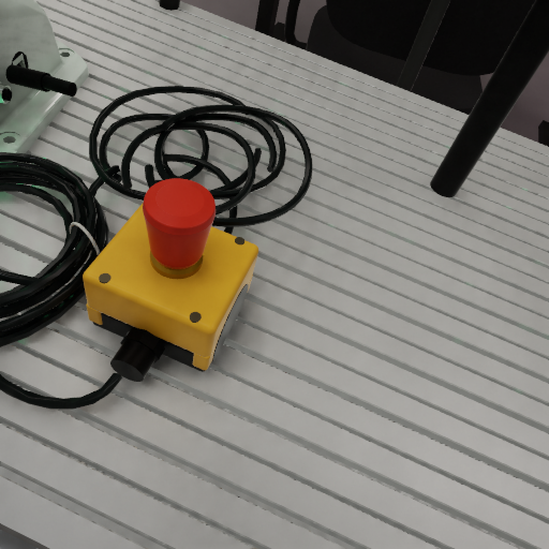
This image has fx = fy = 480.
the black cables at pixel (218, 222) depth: 31.7cm
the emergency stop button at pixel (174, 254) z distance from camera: 25.2cm
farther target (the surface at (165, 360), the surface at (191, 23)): The surface at (191, 23)
